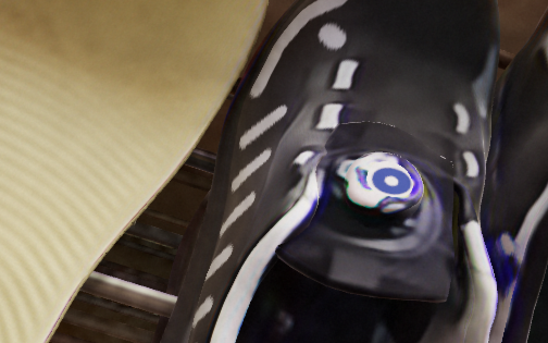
From the look of it, the point at (x=486, y=325) is 25.2 cm from the camera.
The estimated depth of the point at (x=199, y=326) from the camera is 26.0 cm.
The camera sees the point at (x=278, y=39) at a depth of 32.7 cm.
Measured point to point, the point at (x=465, y=95) and the point at (x=278, y=39) are 7.5 cm apart.
